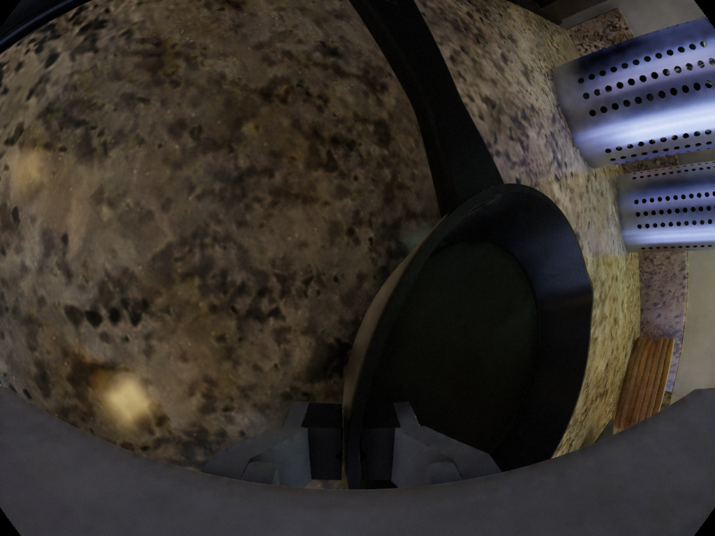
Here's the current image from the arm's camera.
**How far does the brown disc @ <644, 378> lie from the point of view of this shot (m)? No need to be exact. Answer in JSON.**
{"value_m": 0.29}

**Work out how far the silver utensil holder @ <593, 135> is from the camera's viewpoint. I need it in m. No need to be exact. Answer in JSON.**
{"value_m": 0.18}

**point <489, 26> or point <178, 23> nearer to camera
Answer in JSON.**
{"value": "point <178, 23>"}

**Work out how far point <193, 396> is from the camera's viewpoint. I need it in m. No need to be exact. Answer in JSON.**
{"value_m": 0.07}

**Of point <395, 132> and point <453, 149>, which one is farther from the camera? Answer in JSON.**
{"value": "point <395, 132>"}

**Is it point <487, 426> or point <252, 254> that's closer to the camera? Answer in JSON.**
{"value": "point <252, 254>"}

